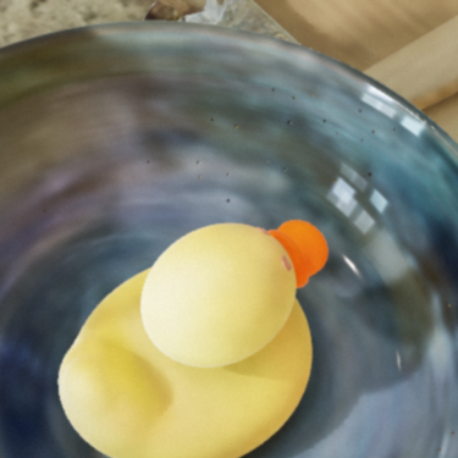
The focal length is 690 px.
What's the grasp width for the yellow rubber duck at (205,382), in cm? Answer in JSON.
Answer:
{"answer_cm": 7.8}
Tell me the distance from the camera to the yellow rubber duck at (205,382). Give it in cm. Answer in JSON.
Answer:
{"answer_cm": 18.6}
